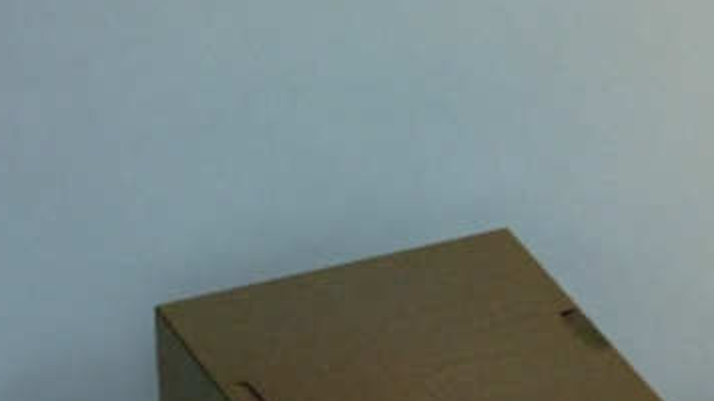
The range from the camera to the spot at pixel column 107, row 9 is 4.52 metres.
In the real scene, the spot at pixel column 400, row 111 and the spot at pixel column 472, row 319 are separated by 0.23 metres, point to point.
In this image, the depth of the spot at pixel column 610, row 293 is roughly 4.84 metres.
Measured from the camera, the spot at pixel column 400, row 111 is 4.68 metres away.
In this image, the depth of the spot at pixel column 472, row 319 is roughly 4.51 metres.
